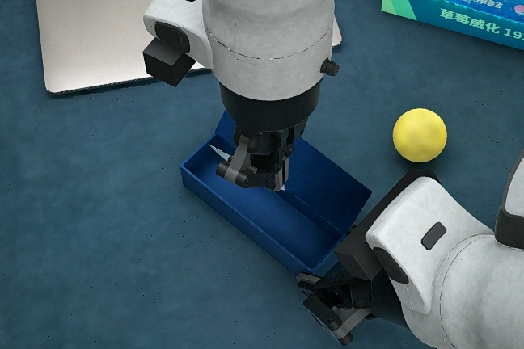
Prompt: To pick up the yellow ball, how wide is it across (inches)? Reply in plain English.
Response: The physical width of the yellow ball comes out to 2.0 inches.

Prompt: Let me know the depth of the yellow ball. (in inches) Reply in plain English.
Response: The camera is separated from the yellow ball by 35.3 inches.

